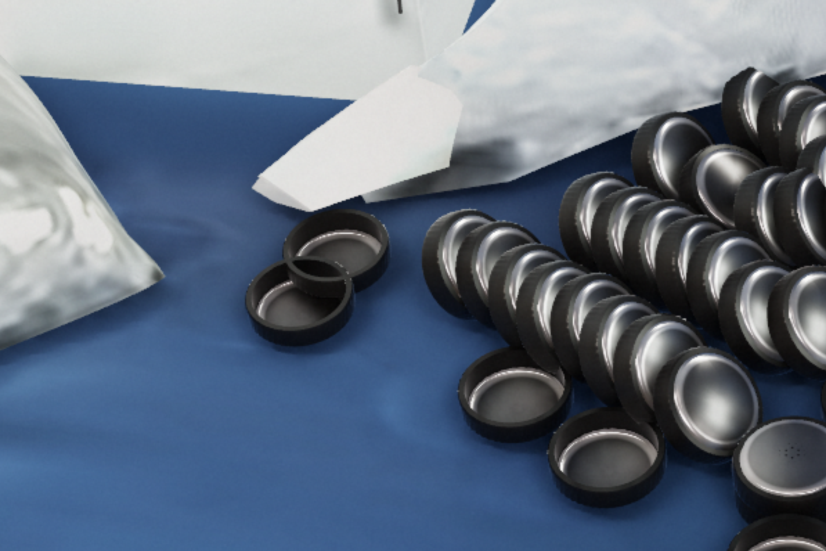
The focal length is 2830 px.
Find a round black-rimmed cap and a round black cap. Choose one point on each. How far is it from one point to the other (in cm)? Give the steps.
Round black-rimmed cap: at (739, 316), depth ≈ 137.9 cm
Round black cap: at (787, 483), depth ≈ 131.7 cm
Gap in the image plane ≈ 8.1 cm
Depth gap = 137.9 - 131.7 = 6.2 cm
Straight-line distance = sqrt(gap in the image plane^2 + depth gap^2) = sqrt(8.1^2 + 6.2^2) = 10.2 cm
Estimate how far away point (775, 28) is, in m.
1.484
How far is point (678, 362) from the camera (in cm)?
135.7
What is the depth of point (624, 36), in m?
1.490
